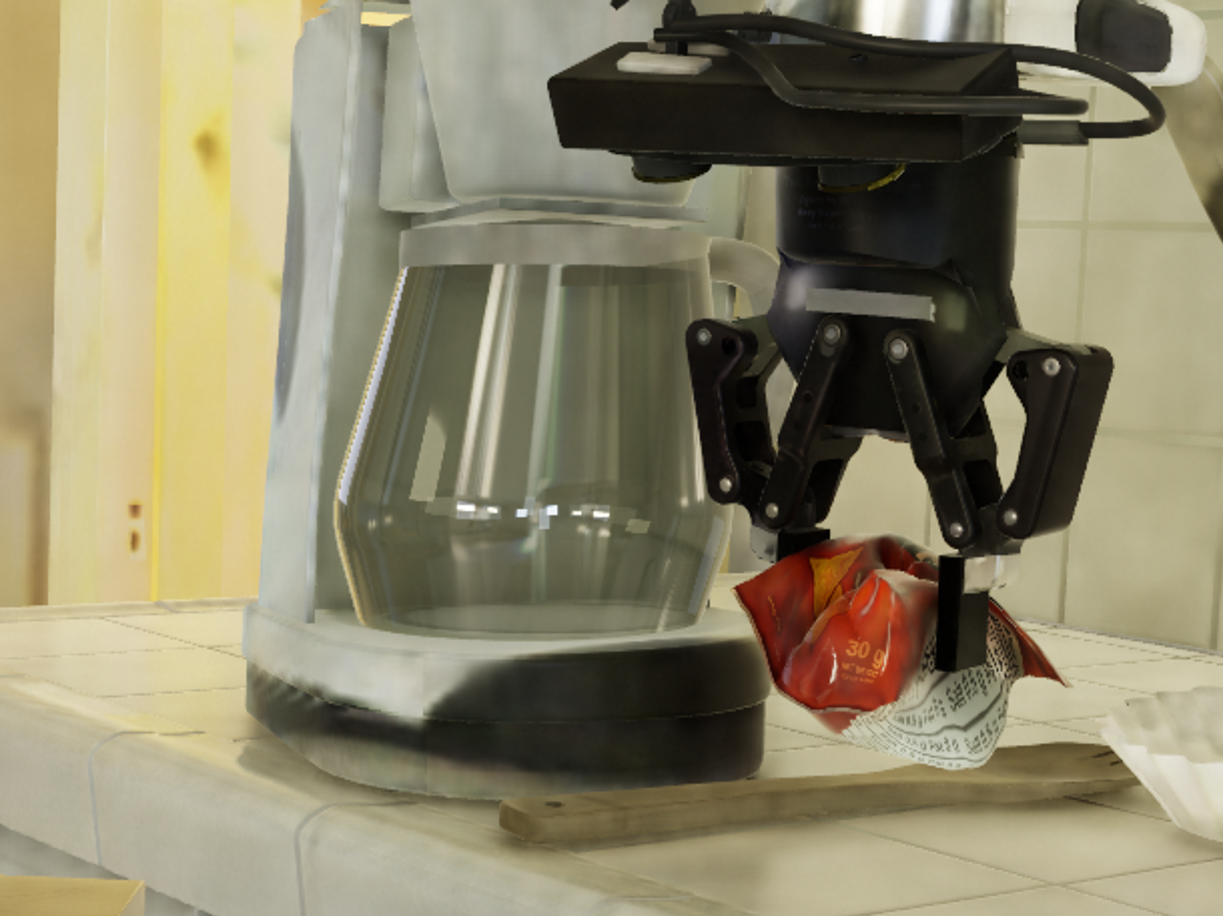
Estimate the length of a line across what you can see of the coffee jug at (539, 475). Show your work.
True size ≈ 15.2 cm
Endpoints: (509, 641), (586, 220)
Size in the image = √((586 − 509)² + (641 − 220)²) = 428 px
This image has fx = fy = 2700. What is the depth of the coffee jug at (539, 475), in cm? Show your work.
Distance from the camera = focal length × true size ÷ size in the image = 2700 × 15.2 ÷ 428 = 95.9 cm
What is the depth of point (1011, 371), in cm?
79.9
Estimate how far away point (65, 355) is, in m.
2.38
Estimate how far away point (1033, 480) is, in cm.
79.8
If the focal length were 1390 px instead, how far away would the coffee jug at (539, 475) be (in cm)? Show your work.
Distance from the camera = focal length × true size ÷ size in the image = 1390 × 15.2 ÷ 428 = 49.4 cm
